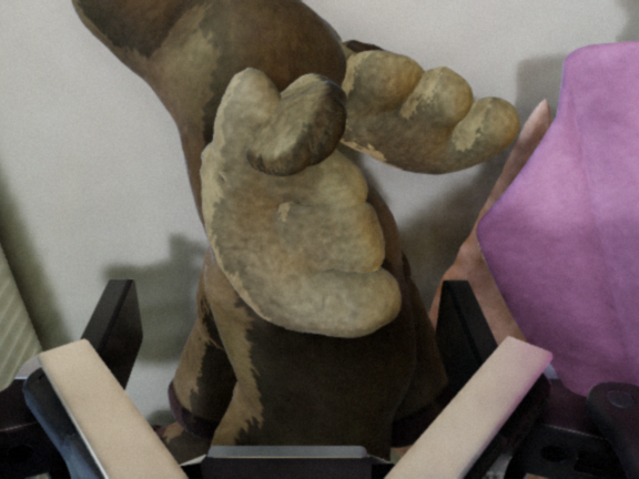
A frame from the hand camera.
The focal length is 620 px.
**If you measured from the camera, would pixel (x=192, y=477) or pixel (x=321, y=424) be closer? Answer in JSON.**
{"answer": "pixel (x=192, y=477)"}

**Can you tell how far pixel (x=523, y=49) is from the camera? Use cm. Roughly is fine. Answer in JSON.**
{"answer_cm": 21}

**Checking: how far is pixel (x=223, y=92) from my camera right now? Use cm. Roughly is fine. Answer in JSON.**
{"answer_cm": 14}

**Based on this photo, what's the distance between pixel (x=403, y=46) and pixel (x=523, y=49)? Use cm. Roughly is fine. Answer in JSON.**
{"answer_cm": 4}

**Give the depth of pixel (x=584, y=376) relative to the camera. Use cm. Roughly is fine. Answer in JSON.**
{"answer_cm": 19}

**Who is nearer to the camera, pixel (x=26, y=403) or pixel (x=403, y=46)? Answer in JSON.**
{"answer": "pixel (x=26, y=403)"}

**Please give distance of pixel (x=26, y=403) from pixel (x=584, y=376). Use cm. Roughly is fine. Answer in JSON.**
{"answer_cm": 15}

**Estimate, in the real 3D scene, the distance from pixel (x=192, y=477) to pixel (x=321, y=424). Use cm. Roughly is fine. Answer in JSON.**
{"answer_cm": 6}

